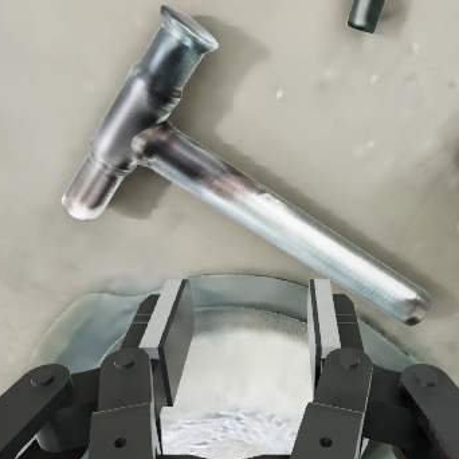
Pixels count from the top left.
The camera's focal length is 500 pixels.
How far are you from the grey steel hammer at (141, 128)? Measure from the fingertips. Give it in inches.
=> 5.4 in.
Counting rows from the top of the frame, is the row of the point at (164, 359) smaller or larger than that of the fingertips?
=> Larger.
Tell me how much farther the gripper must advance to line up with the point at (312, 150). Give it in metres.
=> 0.144 m.
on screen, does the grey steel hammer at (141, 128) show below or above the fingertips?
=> Above.
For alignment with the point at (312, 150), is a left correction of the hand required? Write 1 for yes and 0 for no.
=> 0
